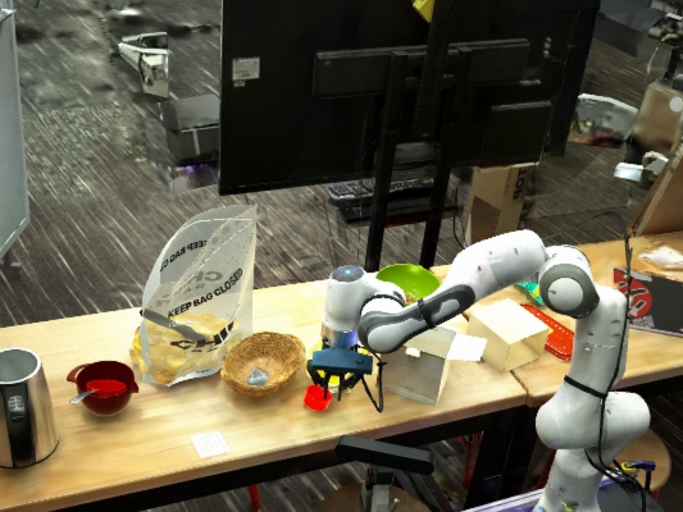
Q: I need the actual distance from the cream box located at (501, 319) to the wicker basket located at (272, 365), not the on-screen one.
A: 0.61 m
Q: I need the actual distance from the silver jug located at (10, 410) to the red mixing bowl located at (109, 368), not the on-screen one.
A: 0.34 m
Q: I need the actual distance from the translucent plastic bag located at (182, 298) to the point at (291, 432), not the on-screen one.
A: 0.39 m
Q: I need the actual distance from the point at (552, 333) to the point at (633, 337), not the on-screen one.
A: 0.24 m
Q: I need the actual distance from the point at (590, 425) to the point at (441, 379), not the on-screen one.
A: 0.39 m
